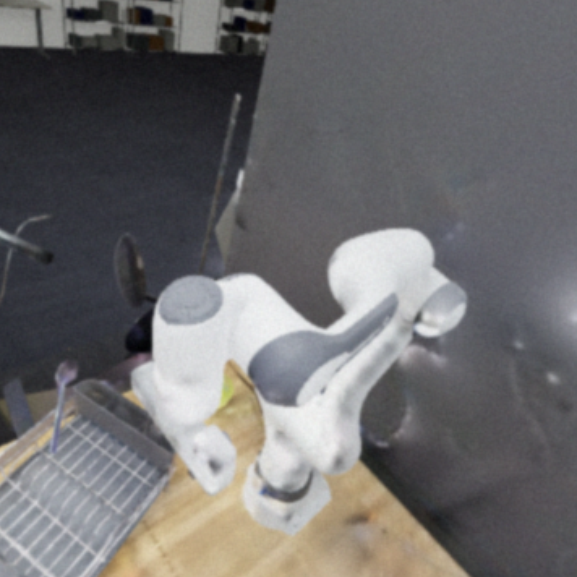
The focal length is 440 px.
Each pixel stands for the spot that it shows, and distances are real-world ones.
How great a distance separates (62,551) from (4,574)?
0.11m

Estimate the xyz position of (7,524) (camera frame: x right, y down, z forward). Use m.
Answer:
(-0.611, 0.497, 0.881)

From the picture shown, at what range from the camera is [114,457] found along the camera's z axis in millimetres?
1035

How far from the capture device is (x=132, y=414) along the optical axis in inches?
41.70

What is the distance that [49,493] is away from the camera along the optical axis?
94.8 centimetres

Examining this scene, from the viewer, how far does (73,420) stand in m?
1.07

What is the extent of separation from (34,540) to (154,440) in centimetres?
31.0

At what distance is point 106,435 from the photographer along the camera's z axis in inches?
42.04

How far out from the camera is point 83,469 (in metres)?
1.01

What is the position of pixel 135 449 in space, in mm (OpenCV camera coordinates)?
(-392, 387, 1041)

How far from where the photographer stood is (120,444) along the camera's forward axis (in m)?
1.08

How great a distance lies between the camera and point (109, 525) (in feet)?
3.07
